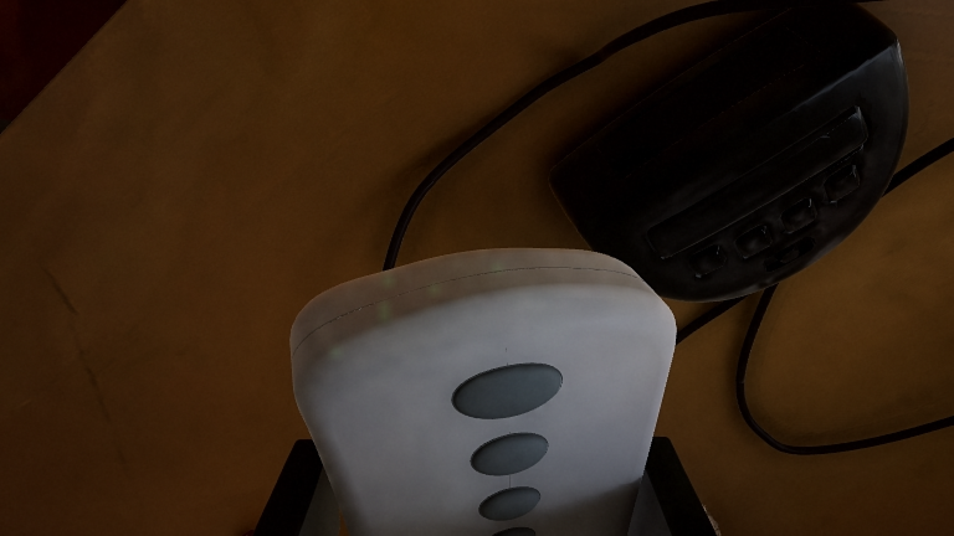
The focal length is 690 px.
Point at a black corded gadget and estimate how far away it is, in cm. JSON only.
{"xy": [764, 138], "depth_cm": 18.6}
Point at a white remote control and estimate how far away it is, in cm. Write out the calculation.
Location: (560, 396)
Edge pixels: (294, 392), (663, 392)
Size in pixels = 663 - 294 = 369 px
Actual size: about 5.7 cm
Distance = focal length * actual size / size in pixels = 690 * 5.7 / 369 = 10.7 cm
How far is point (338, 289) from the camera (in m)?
0.111
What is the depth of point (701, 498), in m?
0.329
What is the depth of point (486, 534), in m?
0.111
